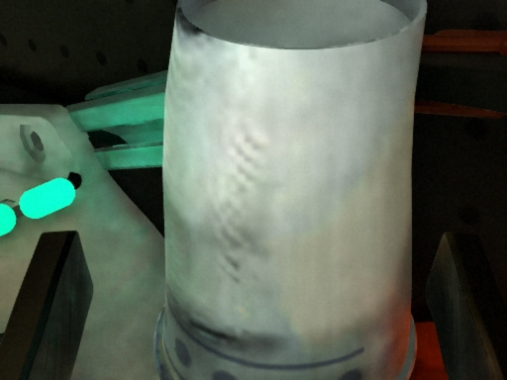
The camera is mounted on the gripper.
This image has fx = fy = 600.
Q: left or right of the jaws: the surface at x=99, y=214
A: left
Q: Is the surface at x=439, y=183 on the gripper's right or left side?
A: right
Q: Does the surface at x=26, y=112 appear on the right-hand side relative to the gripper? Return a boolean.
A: false
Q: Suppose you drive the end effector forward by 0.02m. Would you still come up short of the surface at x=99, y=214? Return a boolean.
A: true
